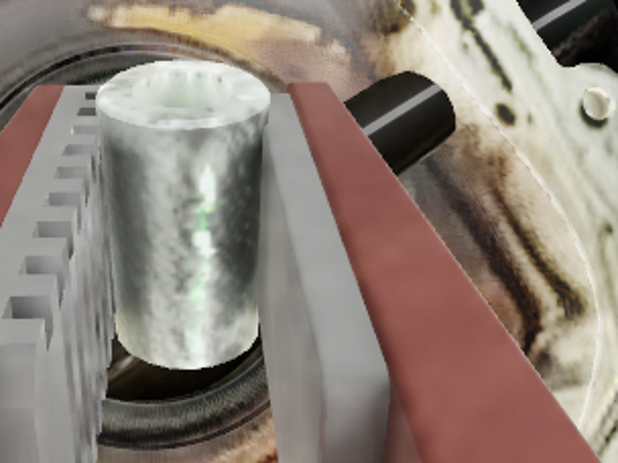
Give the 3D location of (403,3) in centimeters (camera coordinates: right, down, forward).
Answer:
(1.7, -4.2, 14.8)

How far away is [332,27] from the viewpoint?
148 millimetres

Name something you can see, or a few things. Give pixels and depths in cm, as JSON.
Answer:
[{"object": "small silver socket", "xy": [181, 145], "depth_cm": 5.9}]

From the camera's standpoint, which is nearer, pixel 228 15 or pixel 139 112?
pixel 139 112

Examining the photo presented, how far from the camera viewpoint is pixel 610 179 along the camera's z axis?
0.518 feet

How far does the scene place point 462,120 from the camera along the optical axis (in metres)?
0.15

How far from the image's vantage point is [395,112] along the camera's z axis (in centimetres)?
14.7

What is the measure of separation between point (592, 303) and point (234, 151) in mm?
111

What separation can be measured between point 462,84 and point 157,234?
10.0 cm

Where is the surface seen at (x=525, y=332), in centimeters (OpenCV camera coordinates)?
(3.9, 1.8, 15.3)

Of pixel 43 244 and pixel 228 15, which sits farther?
pixel 228 15

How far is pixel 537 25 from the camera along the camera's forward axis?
0.528 ft

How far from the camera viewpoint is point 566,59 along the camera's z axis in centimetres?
16.5

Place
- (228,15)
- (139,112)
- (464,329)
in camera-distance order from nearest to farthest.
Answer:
(464,329) < (139,112) < (228,15)

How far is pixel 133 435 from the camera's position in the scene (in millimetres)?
125

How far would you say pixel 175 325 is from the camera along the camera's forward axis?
0.07m

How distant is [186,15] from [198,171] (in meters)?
0.09

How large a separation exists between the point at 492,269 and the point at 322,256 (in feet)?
0.37
